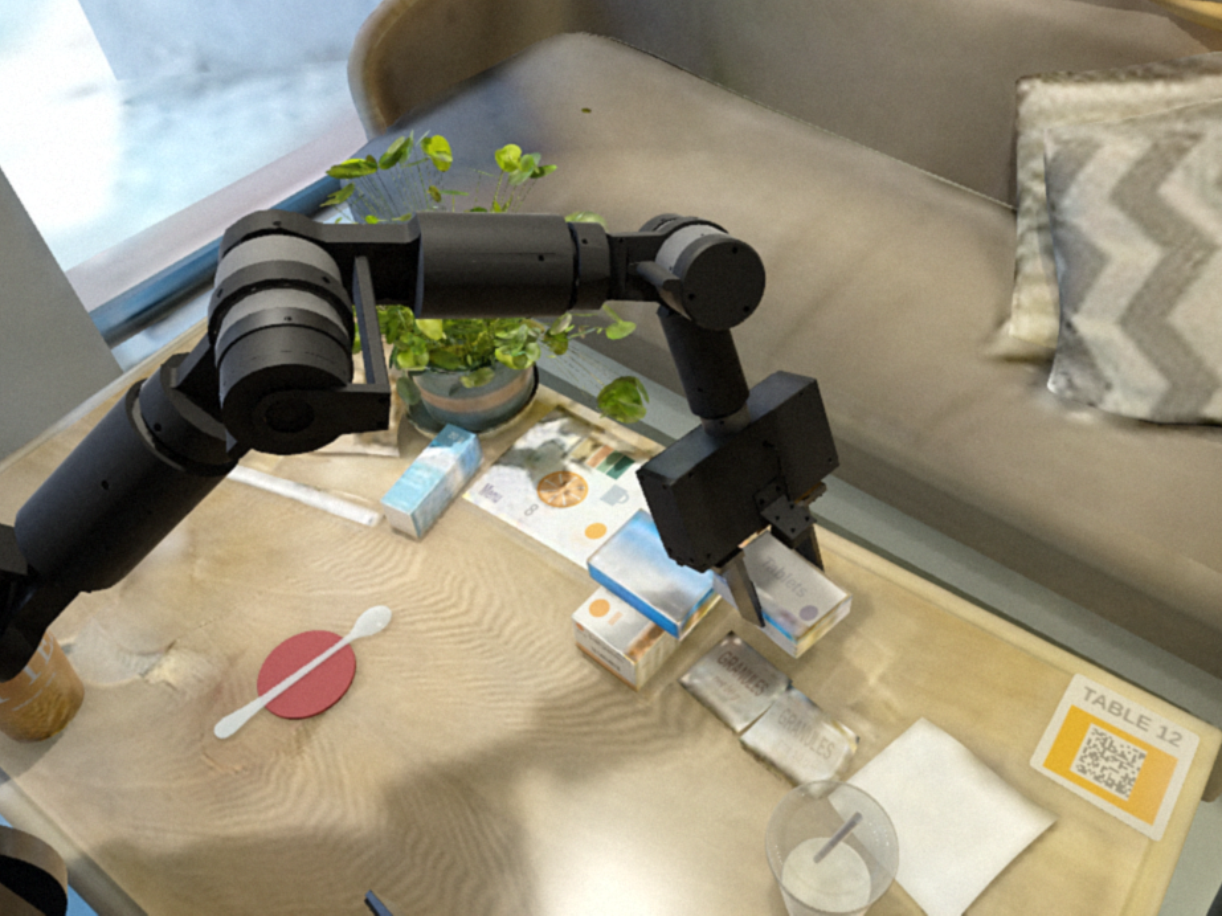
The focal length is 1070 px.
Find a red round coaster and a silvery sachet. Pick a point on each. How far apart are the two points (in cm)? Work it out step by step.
Red round coaster: at (309, 700), depth ≈ 94.4 cm
Silvery sachet: at (743, 685), depth ≈ 92.7 cm
Gap in the image plane ≈ 38.2 cm
Depth gap = 94.4 - 92.7 = 1.7 cm
Total distance = sqrt(gap in the image plane^2 + depth gap^2) = sqrt(38.2^2 + 1.7^2) = 38.2 cm
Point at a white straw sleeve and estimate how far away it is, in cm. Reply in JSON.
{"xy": [355, 503], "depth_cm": 109.6}
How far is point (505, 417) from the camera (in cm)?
114.8
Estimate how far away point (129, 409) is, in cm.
59.9
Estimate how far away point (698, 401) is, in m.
0.787
